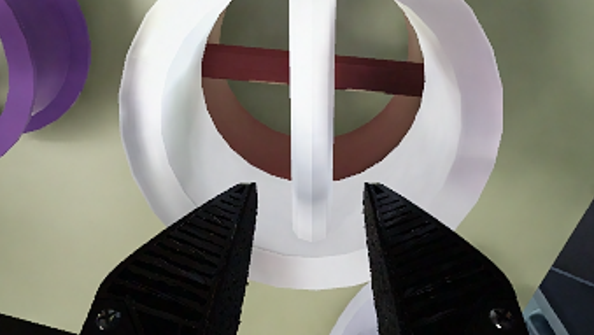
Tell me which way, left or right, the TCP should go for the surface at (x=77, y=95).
To grasp the surface at (x=77, y=95), the jaws have to slide left.
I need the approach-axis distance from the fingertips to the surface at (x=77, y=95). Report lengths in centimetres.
Ignoring sideways offset, the surface at (x=77, y=95) is ahead of the fingertips along the gripper's axis by 14.9 cm.
